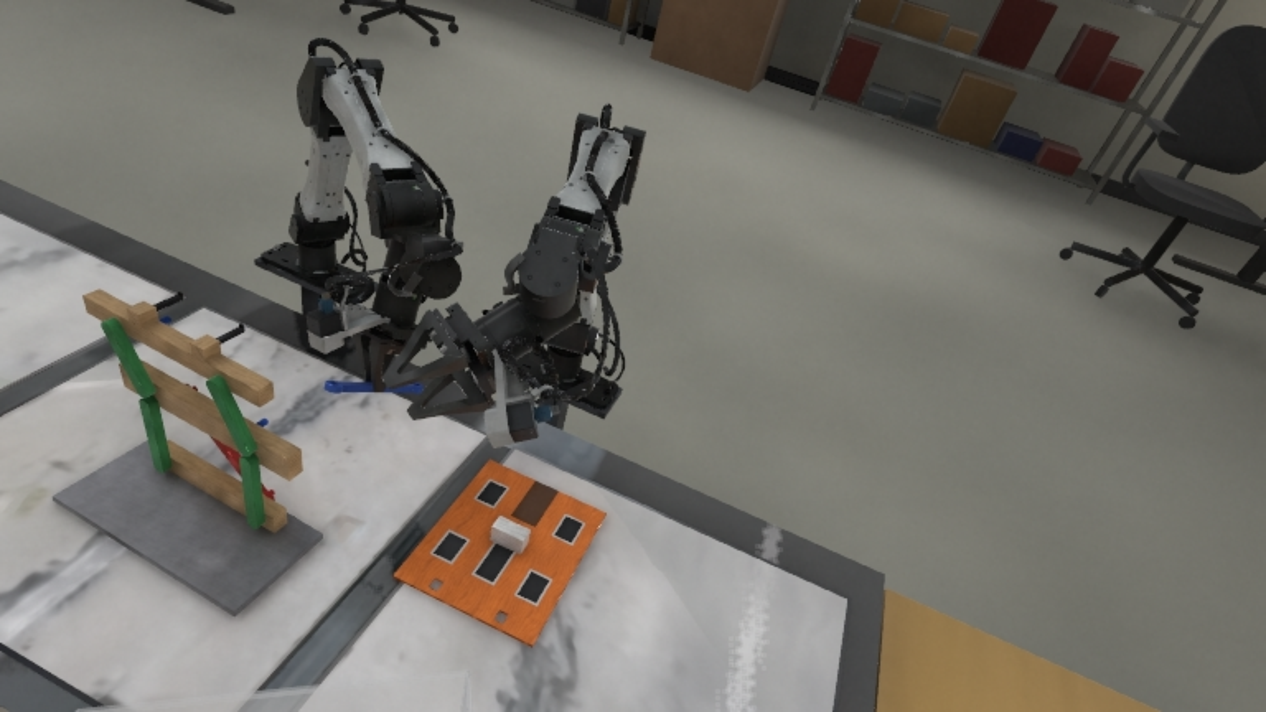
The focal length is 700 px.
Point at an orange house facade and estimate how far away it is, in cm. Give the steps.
Position in the image: (505, 541)
Edges: (443, 515), (568, 581)
Size in the image = sqrt((568 - 443)^2 + (581 - 515)^2) = 141 px
True size: about 18.8 cm
Depth = focal length * true size / size in the image = 700 * 18.8 / 141 = 93.3 cm
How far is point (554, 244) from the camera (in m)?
0.660
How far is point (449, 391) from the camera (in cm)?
112.9
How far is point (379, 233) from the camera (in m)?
0.865
